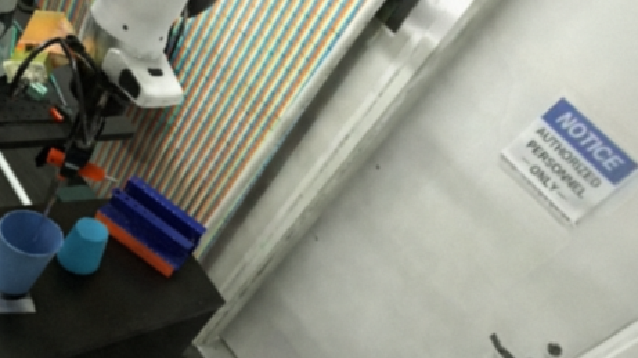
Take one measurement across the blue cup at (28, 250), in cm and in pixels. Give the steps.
Physical size: about 13.4 cm
Edges: (23, 294), (33, 211)
Size in the image = sqrt((33 - 23)^2 + (294 - 211)^2) = 84 px
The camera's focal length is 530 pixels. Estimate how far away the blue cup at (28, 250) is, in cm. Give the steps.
Distance from the camera = focal length * physical size / size in the image = 530 * 13.4 / 84 = 84.5 cm
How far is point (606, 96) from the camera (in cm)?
137.0
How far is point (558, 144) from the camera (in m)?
1.454
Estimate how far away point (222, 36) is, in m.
1.758
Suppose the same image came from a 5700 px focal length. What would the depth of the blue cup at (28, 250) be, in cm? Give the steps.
Distance from the camera = focal length * physical size / size in the image = 5700 * 13.4 / 84 = 909.3 cm
